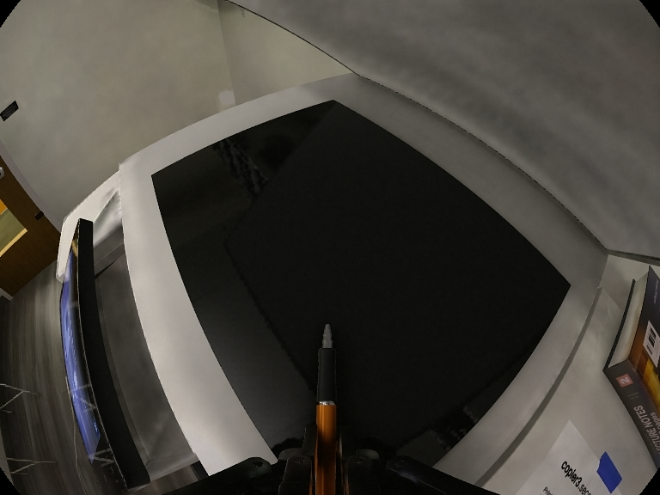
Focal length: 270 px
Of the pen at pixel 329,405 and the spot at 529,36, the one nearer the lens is the spot at 529,36.
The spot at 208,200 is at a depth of 279 mm.
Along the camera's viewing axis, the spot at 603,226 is 179 mm out.
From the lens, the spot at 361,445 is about 149 mm away.
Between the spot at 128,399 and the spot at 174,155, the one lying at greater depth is the spot at 174,155.
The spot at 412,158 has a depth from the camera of 317 mm.
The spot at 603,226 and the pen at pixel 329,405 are 307 mm apart.
